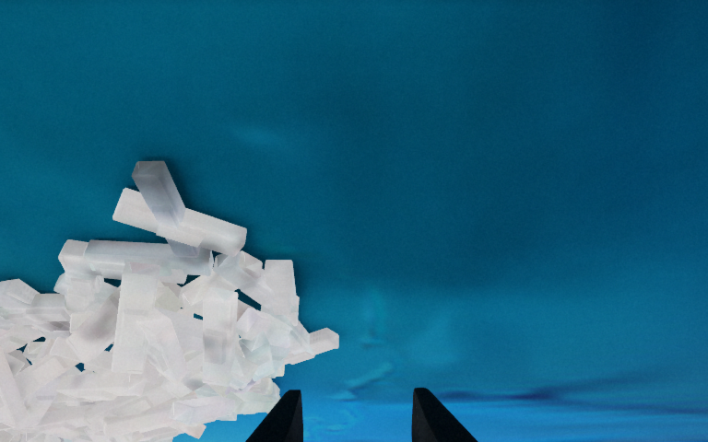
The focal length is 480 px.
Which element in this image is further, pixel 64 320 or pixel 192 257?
pixel 64 320

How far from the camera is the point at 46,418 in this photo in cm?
16.7

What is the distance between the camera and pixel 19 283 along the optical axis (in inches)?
5.24

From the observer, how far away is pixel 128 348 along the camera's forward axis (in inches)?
4.37

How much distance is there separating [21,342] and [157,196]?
0.302ft

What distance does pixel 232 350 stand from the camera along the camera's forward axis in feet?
0.404

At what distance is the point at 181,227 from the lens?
107 mm

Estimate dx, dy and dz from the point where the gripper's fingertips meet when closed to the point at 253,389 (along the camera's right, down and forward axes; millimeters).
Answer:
(-39, 22, 76)

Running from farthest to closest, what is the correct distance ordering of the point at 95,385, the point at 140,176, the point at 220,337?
the point at 95,385 → the point at 220,337 → the point at 140,176

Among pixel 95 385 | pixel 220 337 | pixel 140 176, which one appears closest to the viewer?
pixel 140 176

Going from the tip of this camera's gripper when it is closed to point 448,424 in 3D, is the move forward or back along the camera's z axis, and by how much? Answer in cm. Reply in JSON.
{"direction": "back", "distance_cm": 2.3}

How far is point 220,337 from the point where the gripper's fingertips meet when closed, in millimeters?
37

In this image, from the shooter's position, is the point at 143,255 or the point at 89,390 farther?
the point at 89,390

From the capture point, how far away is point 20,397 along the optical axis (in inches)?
5.69

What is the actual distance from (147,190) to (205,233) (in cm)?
1.7

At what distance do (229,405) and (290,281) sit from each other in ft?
0.214

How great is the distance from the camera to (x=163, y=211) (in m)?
0.102

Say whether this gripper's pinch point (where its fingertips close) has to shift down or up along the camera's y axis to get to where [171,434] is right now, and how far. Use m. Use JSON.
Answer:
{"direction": "down", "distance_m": 0.040}

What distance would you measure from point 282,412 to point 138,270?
1.70 inches

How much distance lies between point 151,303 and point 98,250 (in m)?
0.023

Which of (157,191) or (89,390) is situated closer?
(157,191)

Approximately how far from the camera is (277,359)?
0.161 m

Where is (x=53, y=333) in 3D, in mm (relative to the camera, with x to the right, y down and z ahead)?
(-92, 35, 148)

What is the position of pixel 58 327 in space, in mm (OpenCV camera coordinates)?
(-87, 32, 142)

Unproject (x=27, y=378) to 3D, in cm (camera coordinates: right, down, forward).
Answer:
(-9.9, 4.8, 14.5)

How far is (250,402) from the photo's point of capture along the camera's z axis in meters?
0.172

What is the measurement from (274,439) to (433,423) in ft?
0.093
